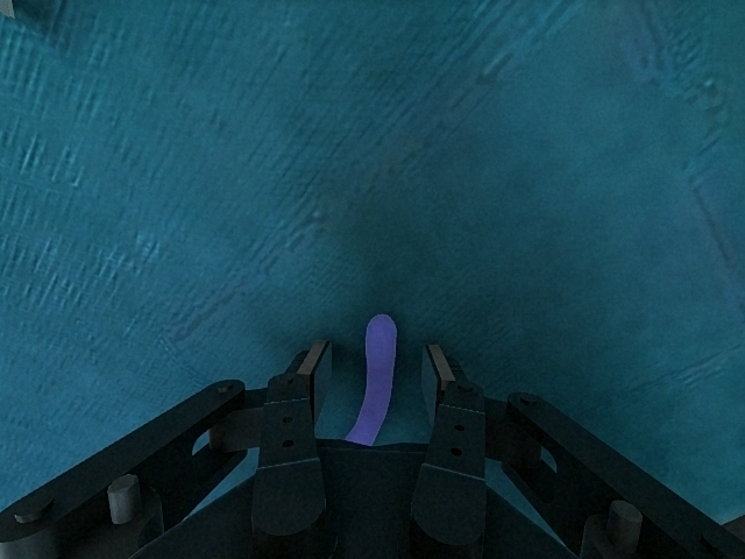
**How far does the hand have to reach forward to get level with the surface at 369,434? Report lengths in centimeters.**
0.5 cm.

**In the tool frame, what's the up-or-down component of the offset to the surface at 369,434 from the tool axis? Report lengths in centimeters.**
Down by 3.9 cm.

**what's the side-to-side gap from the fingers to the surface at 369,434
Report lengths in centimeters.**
Left by 0.3 cm.

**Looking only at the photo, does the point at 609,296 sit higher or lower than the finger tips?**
Higher.

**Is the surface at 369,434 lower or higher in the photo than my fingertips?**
Lower.

